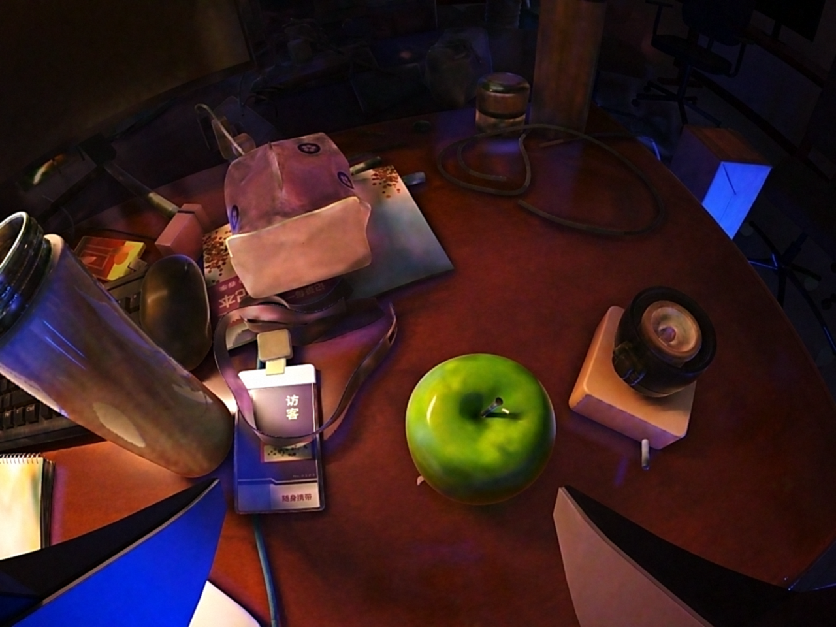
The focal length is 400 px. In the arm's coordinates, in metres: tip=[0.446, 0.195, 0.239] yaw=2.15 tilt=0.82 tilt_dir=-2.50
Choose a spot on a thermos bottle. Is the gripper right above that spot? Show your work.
Thermos bottle: pixel (156, 406)
Where the gripper would land: (423, 536)
Offset right in the picture ≈ -0.132 m
Offset up in the picture ≈ 0.047 m
Picture right, in the arm's axes = (cos(yaw), sin(yaw)) = (cos(2.15), sin(2.15)) = (-0.547, 0.837)
Picture up, in the arm's axes = (-sin(yaw), cos(yaw)) = (-0.837, -0.547)
Move = offset right × picture right + offset up × picture up = -0.132 × (-0.547, 0.837) + 0.047 × (-0.837, -0.547) = (0.033, -0.136) m
New position = tip + move = (0.446, 0.195) + (0.033, -0.136) = (0.479, 0.059) m
Distance to move = √(0.033² + (-0.136)²) = 0.140 m
Lined up (within 0.02 m)? 0.140 ≥ 0.02, so no
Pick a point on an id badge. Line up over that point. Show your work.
Id badge: pixel (272, 477)
Where the gripper would land: (423, 536)
Offset right in the picture ≈ -0.095 m
Offset up in the picture ≈ 0.032 m
Picture right, in the arm's axes = (cos(yaw), sin(yaw)) = (cos(2.15), sin(2.15)) = (-0.547, 0.837)
Picture up, in the arm's axes = (-sin(yaw), cos(yaw)) = (-0.837, -0.547)
Move = offset right × picture right + offset up × picture up = -0.095 × (-0.547, 0.837) + 0.032 × (-0.837, -0.547) = (0.025, -0.097) m
New position = tip + move = (0.446, 0.195) + (0.025, -0.097) = (0.471, 0.098) m
Distance to move = √(0.025² + (-0.097)²) = 0.100 m
Lined up already (within 0.02 m)? 0.100 ≥ 0.02, so no
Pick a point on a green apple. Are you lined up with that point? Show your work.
Green apple: pixel (471, 405)
Where the gripper would land: (423, 536)
Offset right in the picture ≈ 0.028 m
Offset up in the picture ≈ 0.059 m
Picture right, in the arm's axes = (cos(yaw), sin(yaw)) = (cos(2.15), sin(2.15)) = (-0.547, 0.837)
Picture up, in the arm's axes = (-sin(yaw), cos(yaw)) = (-0.837, -0.547)
Move = offset right × picture right + offset up × picture up = 0.028 × (-0.547, 0.837) + 0.059 × (-0.837, -0.547) = (-0.065, -0.009) m
New position = tip + move = (0.446, 0.195) + (-0.065, -0.009) = (0.381, 0.186) m
Distance to move = √((-0.065)² + (-0.009)²) = 0.066 m
Lined up (within 0.02 m)? 0.066 ≥ 0.02, so no
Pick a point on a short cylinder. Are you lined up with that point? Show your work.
Short cylinder: pixel (498, 91)
Where the gripper would land: (423, 536)
Offset right in the picture ≈ 0.090 m
Offset up in the picture ≈ 0.410 m
Picture right, in the arm's axes = (cos(yaw), sin(yaw)) = (cos(2.15), sin(2.15)) = (-0.547, 0.837)
Picture up, in the arm's axes = (-sin(yaw), cos(yaw)) = (-0.837, -0.547)
Move = offset right × picture right + offset up × picture up = 0.090 × (-0.547, 0.837) + 0.410 × (-0.837, -0.547) = (-0.392, -0.149) m
New position = tip + move = (0.446, 0.195) + (-0.392, -0.149) = (0.054, 0.046) m
Distance to move = √((-0.392)² + (-0.149)²) = 0.419 m
Lined up (within 0.02 m)? 0.419 ≥ 0.02, so no
